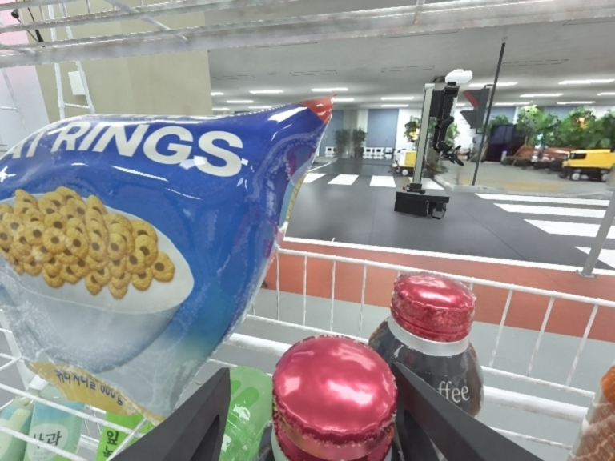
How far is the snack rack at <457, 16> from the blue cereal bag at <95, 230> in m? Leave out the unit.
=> 0.256
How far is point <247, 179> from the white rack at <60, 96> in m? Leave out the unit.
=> 1.710
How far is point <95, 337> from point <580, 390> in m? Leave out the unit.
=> 0.351
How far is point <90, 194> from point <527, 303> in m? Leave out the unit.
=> 1.968
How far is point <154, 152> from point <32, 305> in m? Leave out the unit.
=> 0.156
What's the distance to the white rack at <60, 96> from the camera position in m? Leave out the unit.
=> 1.273
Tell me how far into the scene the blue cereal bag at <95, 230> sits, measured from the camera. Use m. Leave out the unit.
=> 0.174
